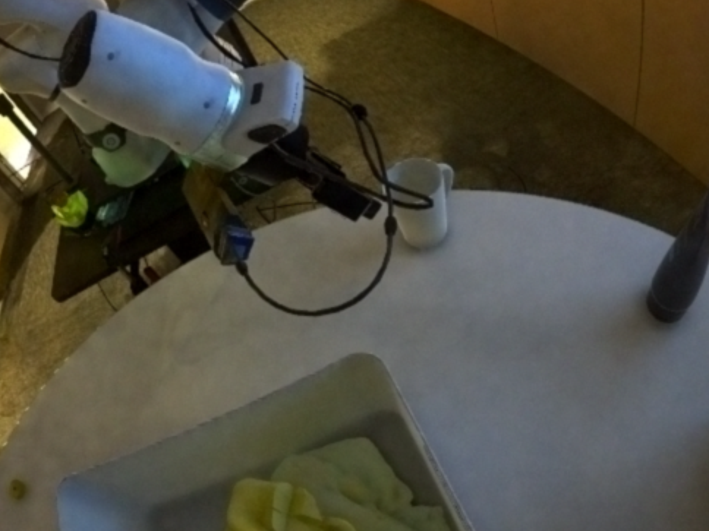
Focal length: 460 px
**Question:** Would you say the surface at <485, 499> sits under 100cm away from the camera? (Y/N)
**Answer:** Y.

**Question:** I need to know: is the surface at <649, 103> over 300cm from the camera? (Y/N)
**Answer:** N.

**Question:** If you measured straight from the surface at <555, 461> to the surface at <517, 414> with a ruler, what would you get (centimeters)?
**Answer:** 7.1

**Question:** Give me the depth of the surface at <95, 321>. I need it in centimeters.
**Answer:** 178.3

